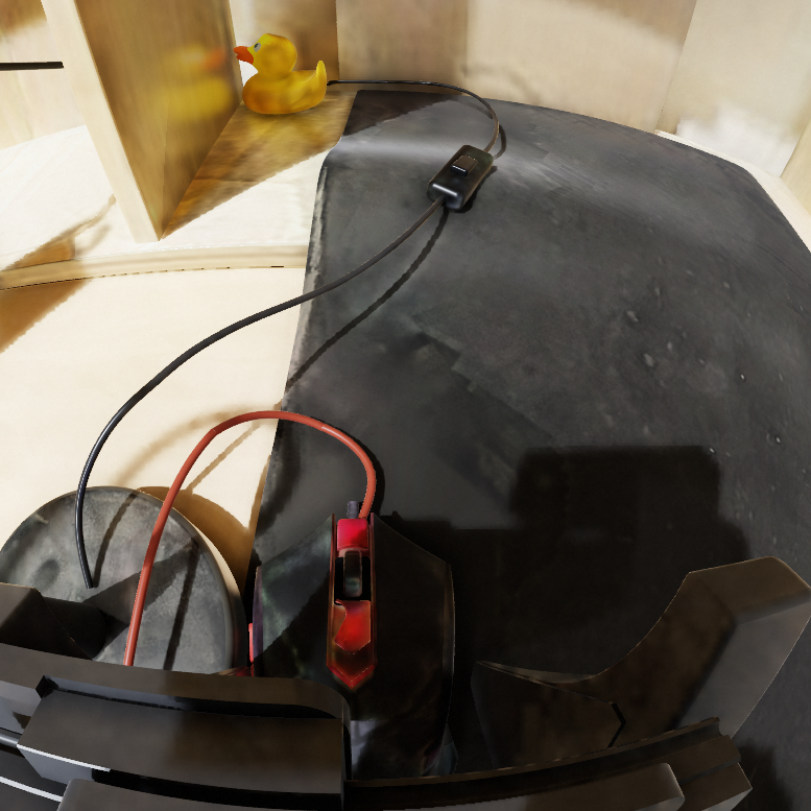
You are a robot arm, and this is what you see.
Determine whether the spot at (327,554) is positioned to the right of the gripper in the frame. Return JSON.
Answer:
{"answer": false}
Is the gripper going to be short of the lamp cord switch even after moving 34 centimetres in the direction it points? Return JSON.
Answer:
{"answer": false}
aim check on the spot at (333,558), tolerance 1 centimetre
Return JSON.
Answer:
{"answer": false}
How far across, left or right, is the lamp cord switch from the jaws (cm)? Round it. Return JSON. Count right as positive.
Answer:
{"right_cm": 4}
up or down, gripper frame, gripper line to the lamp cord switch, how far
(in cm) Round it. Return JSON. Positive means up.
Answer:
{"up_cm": 17}
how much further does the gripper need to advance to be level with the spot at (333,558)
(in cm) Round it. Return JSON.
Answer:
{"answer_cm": 2}
